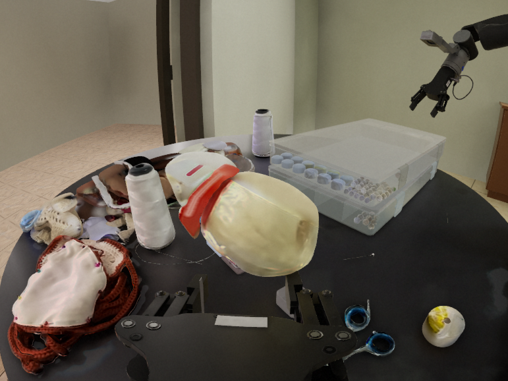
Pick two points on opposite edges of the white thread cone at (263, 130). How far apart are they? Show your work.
Actual size ≈ 11.5 cm
Opposite edges: (263, 108), (263, 158)
Size in the image = 158 − 108 = 50 px
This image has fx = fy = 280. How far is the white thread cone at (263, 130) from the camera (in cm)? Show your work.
Depth = focal length × actual size / size in the image = 280 × 11.5 / 50 = 64.4 cm
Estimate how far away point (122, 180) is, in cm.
38.9
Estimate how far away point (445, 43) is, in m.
0.56
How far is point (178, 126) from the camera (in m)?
1.26
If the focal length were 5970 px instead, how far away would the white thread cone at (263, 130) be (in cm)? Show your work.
Depth = focal length × actual size / size in the image = 5970 × 11.5 / 50 = 1373.1 cm
